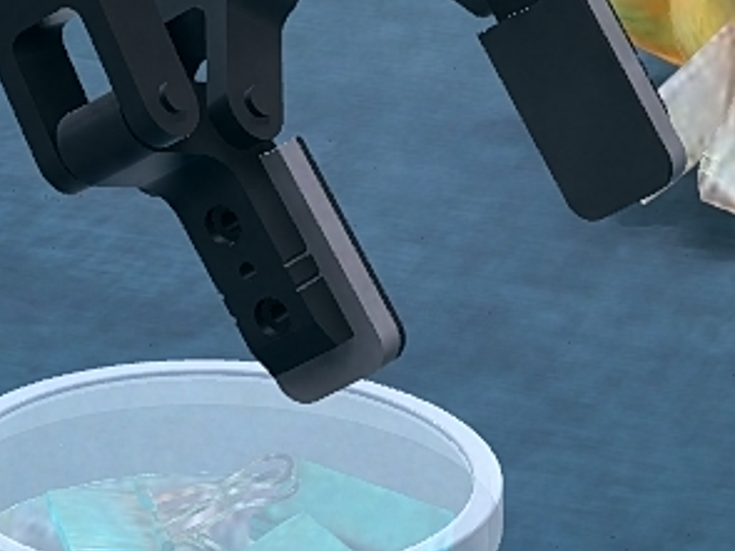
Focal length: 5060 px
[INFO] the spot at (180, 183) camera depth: 77 centimeters
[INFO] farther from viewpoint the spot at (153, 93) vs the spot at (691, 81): The spot at (691, 81)
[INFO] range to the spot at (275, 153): 77 centimeters
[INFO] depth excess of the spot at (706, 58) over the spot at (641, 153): 34 centimeters
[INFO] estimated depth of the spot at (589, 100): 85 centimeters
